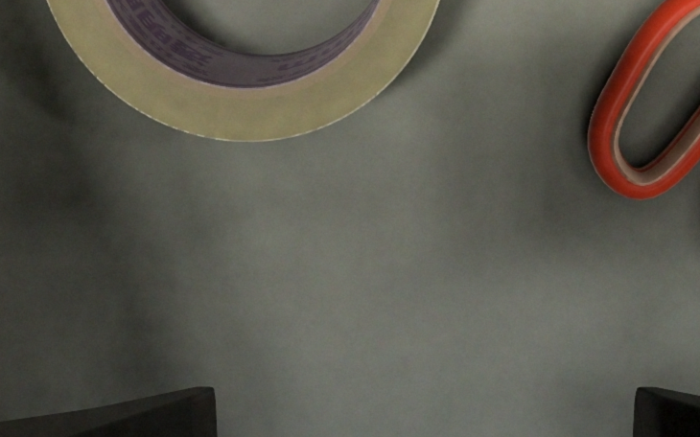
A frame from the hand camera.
Seen from the camera, of point (66, 420) and point (230, 122) the further one is point (230, 122).
Point (101, 62) and point (314, 52) are 0.064 m apart.
Looking through the camera, point (389, 64) is about 0.318 m away.
